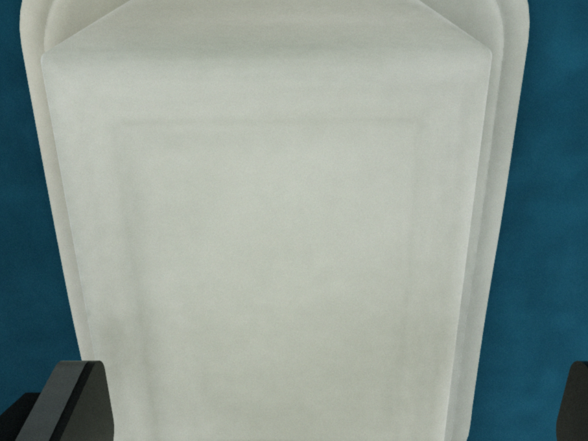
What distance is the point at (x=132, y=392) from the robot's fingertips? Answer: Distance is 45 mm.
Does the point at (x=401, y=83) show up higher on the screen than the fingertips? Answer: Yes.
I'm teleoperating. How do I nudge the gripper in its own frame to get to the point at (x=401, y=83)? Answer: You'd move 10 mm right, 56 mm up and 8 mm forward.
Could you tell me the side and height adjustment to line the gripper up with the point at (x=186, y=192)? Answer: Translate 28 mm left and 35 mm up.
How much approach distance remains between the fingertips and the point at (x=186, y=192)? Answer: 8 mm forward.
